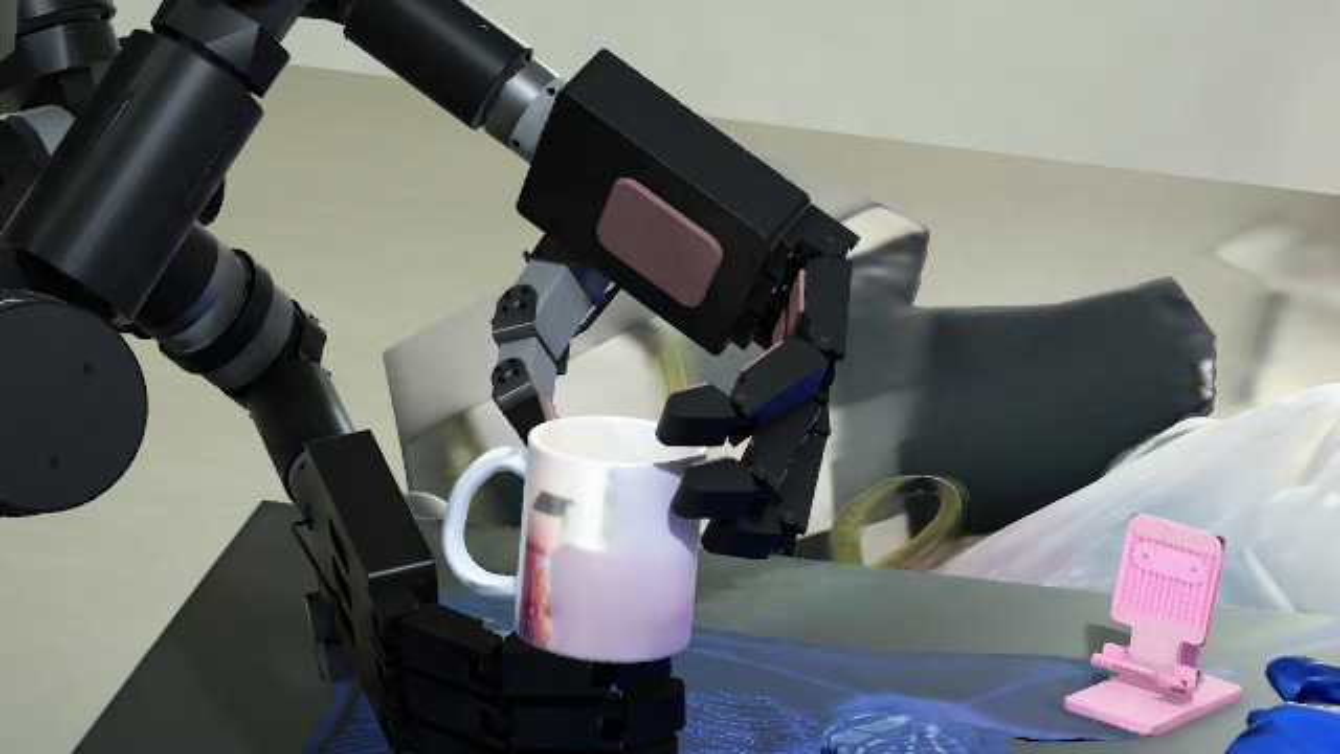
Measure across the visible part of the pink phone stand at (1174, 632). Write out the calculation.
Actual span ~ 13.4 cm
Opposite edges: (1140, 734), (1208, 532)
Apparent span = sqrt((1208 - 1140)**2 + (734 - 532)**2) = 213 px
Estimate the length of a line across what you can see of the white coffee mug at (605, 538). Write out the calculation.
Actual span ~ 12.8 cm
Opposite edges: (441, 524), (698, 547)
Apparent span = sqrt((698 - 441)**2 + (547 - 524)**2) = 258 px
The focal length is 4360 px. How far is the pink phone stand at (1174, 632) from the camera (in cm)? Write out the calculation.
Depth = focal length * actual span / apparent span = 4360 * 13.4 / 213 = 274.3 cm
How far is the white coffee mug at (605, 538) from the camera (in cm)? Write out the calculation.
Depth = focal length * actual span / apparent span = 4360 * 12.8 / 258 = 216.3 cm
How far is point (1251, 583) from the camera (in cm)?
344.3
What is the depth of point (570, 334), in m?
2.238
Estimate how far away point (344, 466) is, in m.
2.388
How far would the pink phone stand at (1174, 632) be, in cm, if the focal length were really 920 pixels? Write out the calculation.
Depth = focal length * actual span / apparent span = 920 * 13.4 / 213 = 57.9 cm
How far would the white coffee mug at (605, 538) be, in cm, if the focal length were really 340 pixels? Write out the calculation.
Depth = focal length * actual span / apparent span = 340 * 12.8 / 258 = 16.9 cm
